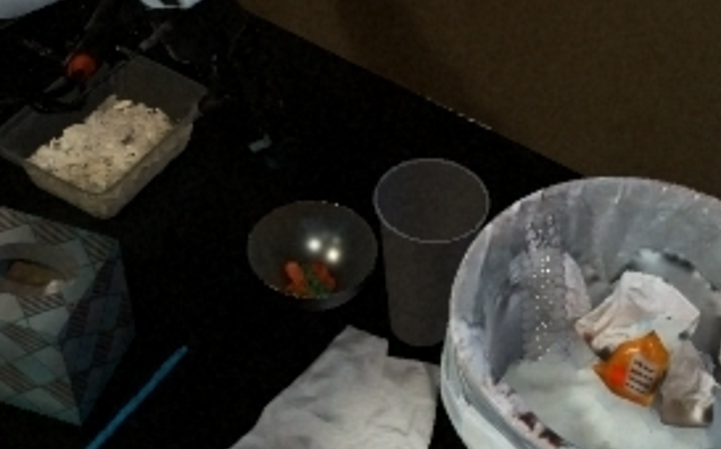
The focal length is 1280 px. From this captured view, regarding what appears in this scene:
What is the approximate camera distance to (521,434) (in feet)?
2.680

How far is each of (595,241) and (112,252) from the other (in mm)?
412

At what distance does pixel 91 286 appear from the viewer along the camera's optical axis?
108.7 cm

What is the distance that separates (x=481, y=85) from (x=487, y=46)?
0.180ft

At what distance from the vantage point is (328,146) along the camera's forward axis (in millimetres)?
1386

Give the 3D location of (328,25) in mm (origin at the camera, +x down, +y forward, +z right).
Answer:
(-224, 1478, -34)

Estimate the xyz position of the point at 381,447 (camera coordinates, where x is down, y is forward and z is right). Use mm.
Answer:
(197, 1121, 18)

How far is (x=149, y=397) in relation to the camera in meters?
1.165

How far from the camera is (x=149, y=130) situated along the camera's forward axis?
1365mm

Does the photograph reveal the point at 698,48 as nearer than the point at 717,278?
No

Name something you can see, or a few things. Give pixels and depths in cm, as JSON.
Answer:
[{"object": "small silver metal bowl", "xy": [291, 225], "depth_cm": 126.3}, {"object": "crumpled white napkin", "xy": [360, 447], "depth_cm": 112.1}]

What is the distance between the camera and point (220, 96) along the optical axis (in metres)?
1.113

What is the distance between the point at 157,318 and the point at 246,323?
0.084 m

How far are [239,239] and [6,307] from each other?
0.941 feet

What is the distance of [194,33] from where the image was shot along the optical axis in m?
1.114

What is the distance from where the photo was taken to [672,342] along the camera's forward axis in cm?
94.1
